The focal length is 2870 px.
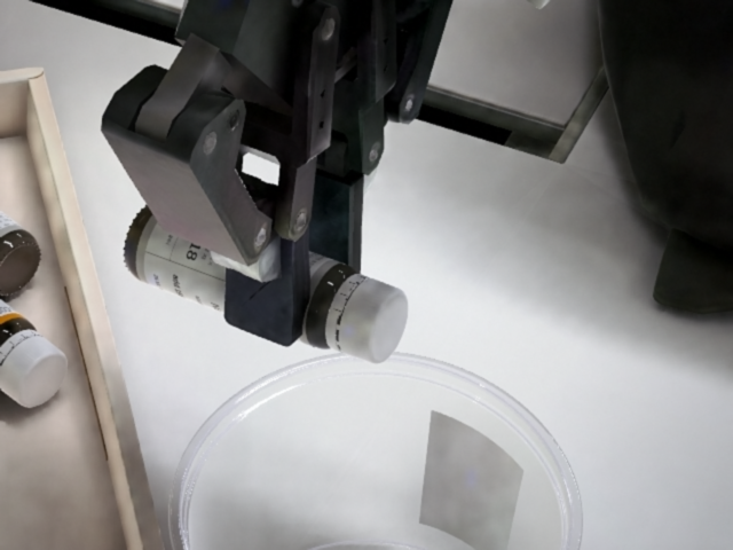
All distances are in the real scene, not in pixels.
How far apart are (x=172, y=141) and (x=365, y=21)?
0.241ft

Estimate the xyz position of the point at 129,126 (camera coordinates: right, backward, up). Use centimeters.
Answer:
(-5.6, -67.7, 3.5)

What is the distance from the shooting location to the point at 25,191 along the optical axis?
98.9 centimetres

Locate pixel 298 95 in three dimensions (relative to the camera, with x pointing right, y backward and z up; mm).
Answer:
(-17, -706, 44)

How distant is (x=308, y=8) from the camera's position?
69.6cm

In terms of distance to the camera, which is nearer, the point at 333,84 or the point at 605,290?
the point at 333,84

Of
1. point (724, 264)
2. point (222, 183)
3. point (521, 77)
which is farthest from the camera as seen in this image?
point (521, 77)

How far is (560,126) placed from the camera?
3.355 feet

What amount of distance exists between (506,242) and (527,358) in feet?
0.180

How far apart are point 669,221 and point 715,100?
0.047 meters

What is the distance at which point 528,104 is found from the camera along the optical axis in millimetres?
1028

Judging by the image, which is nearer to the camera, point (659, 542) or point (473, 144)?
point (659, 542)

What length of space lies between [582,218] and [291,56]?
30.1 cm

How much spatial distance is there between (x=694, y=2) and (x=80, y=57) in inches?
9.09

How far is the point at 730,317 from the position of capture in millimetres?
954

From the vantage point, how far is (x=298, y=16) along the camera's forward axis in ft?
2.284

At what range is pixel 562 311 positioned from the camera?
95.5 centimetres

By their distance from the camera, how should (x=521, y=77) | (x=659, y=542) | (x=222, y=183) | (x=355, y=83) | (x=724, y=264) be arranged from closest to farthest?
(x=222, y=183) → (x=355, y=83) → (x=659, y=542) → (x=724, y=264) → (x=521, y=77)

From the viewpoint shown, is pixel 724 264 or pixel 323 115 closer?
pixel 323 115

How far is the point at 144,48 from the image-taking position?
1.048 meters

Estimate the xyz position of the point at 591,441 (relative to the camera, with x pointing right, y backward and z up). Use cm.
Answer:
(7.2, -91.3, -5.3)

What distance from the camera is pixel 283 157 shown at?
71.8 centimetres

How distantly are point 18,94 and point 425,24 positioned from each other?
0.903 feet
